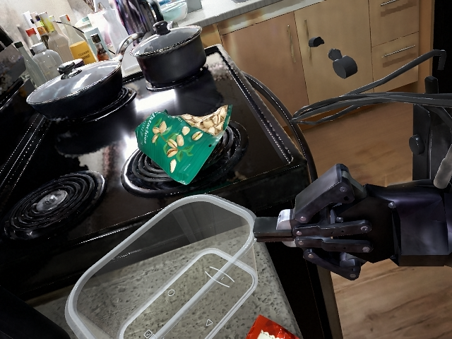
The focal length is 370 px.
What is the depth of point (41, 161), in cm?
80.7
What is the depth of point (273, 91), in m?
2.133
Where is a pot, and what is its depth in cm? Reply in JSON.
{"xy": [164, 65], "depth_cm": 91.5}
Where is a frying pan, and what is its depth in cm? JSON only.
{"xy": [78, 107], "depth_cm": 90.0}
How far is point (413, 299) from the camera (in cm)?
127.8
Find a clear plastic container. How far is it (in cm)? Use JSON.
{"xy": [114, 306], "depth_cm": 40.1}
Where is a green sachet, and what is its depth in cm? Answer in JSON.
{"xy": [162, 137], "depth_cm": 59.7}
